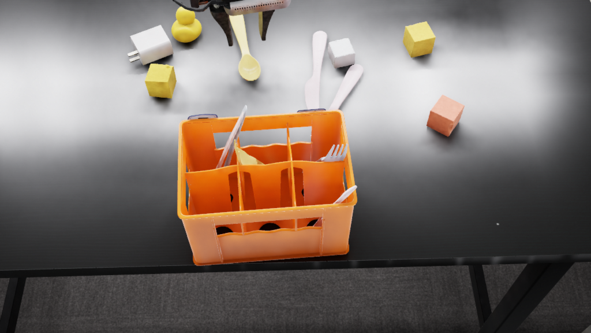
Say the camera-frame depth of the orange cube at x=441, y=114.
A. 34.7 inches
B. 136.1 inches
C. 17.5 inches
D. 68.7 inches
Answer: A
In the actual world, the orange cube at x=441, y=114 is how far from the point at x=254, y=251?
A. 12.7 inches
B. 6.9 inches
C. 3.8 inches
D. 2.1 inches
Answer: A
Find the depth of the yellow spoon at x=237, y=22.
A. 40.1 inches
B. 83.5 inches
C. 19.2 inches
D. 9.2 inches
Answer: A
